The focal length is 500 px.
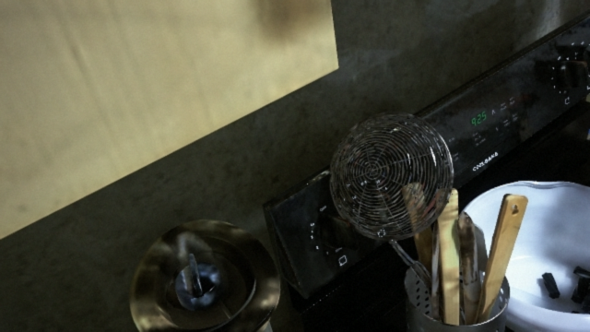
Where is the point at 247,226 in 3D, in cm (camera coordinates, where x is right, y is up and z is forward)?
(-6.9, -8.8, 72.6)

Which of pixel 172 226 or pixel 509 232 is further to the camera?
pixel 172 226

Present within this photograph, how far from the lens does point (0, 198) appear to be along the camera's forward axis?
0.763 feet

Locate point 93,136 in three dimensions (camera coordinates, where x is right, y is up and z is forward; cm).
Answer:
(-10.1, 1.4, 24.8)

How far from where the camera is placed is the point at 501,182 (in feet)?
2.996

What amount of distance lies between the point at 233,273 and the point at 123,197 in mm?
163

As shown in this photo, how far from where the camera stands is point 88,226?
0.577 m

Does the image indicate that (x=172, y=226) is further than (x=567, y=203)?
No

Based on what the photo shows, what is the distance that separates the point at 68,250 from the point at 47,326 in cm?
10.3

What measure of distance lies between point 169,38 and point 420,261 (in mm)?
477

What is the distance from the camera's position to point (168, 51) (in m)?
0.253

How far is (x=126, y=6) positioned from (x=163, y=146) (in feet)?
0.248

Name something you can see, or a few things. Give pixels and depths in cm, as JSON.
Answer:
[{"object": "wooden utensil", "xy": [448, 243], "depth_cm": 59.8}, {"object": "wire strainer", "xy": [359, 229], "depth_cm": 62.1}, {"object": "wooden spatula", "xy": [508, 220], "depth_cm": 56.3}]

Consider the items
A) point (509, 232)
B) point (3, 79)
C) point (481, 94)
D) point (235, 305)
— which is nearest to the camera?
point (3, 79)

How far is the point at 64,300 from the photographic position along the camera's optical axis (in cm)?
59.4

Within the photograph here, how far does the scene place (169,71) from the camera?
0.258 metres

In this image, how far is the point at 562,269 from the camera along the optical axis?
81.8 centimetres

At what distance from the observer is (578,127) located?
101.6 cm
